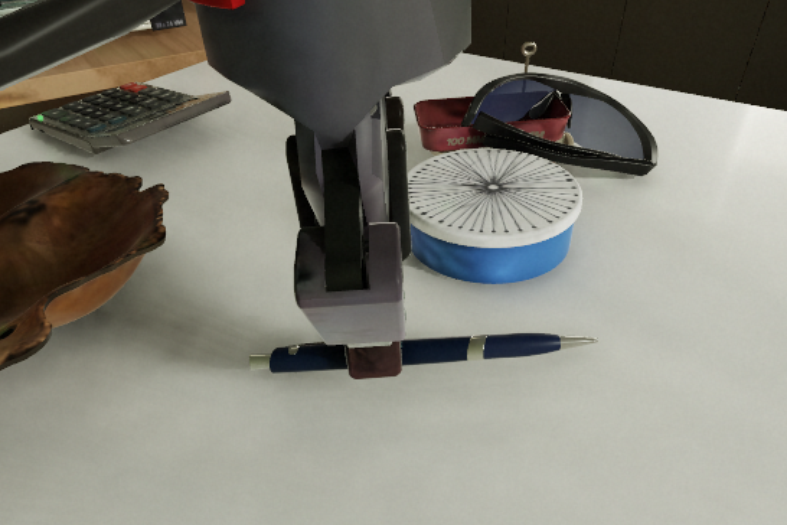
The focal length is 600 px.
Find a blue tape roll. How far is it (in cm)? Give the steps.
Position in the image: (479, 260)
Endpoints: (414, 253), (566, 253)
Span in pixels = 566 − 414 = 152 px
True span ≈ 8.4 cm
Depth = focal length × true span / span in pixels = 600 × 8.4 / 152 = 33.2 cm
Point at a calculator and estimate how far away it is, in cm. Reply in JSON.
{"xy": [149, 103], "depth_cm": 49.6}
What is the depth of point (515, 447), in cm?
24.3
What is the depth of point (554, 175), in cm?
35.0
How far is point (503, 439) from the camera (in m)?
0.247
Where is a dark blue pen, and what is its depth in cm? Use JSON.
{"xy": [474, 349], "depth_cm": 24.8}
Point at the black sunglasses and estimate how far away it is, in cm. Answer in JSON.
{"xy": [600, 114], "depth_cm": 41.7}
